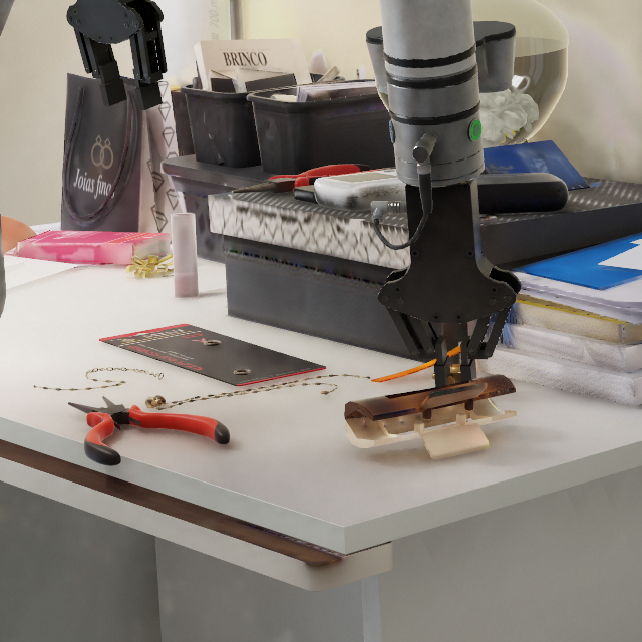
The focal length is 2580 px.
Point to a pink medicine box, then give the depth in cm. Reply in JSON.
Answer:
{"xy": [68, 251], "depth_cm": 218.9}

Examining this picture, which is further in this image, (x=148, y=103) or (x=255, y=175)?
(x=255, y=175)

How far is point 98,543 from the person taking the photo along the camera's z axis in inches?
94.55

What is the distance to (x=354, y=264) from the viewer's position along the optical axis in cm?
182.7

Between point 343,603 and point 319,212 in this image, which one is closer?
point 319,212

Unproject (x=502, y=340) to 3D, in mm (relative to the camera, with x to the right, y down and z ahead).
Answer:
(122, 13, 1742)

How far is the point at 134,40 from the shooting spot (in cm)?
191.6

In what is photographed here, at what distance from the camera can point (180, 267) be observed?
2.03 m

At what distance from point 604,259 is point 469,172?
7.72 inches

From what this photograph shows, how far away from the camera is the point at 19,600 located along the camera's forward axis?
2353 millimetres

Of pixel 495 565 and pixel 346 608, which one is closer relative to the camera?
pixel 495 565

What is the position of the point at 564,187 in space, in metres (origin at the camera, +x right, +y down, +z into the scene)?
(0.172, -0.094, 1.822)

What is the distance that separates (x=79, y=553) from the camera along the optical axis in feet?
7.84

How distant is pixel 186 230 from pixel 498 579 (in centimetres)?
59.4

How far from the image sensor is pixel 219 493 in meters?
1.51

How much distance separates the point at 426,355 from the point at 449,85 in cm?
19.4

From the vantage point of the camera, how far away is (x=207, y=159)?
216.1 cm

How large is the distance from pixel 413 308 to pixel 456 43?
7.29 inches
